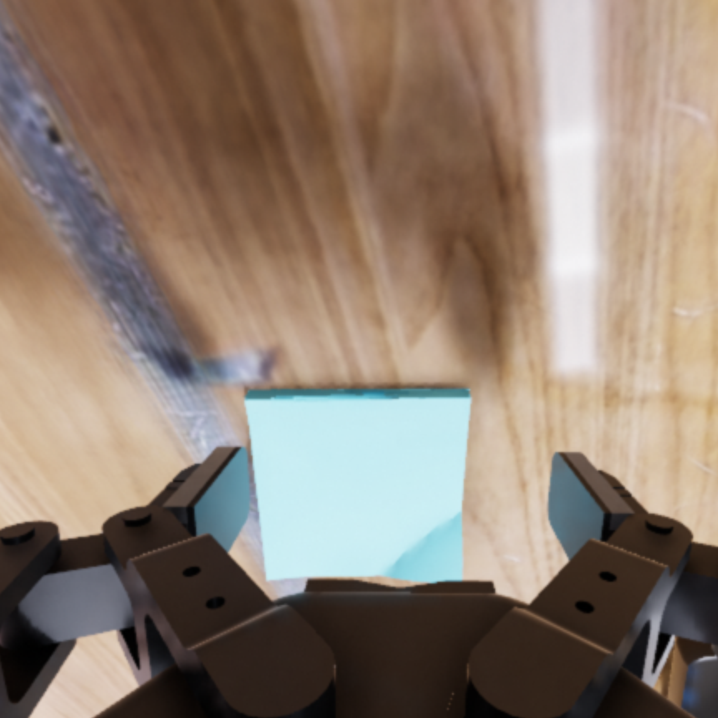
Question: What is the Euclidean distance from the gripper fingertips to the spot at pixel x=278, y=484 (m)? Number only.
Answer: 0.059

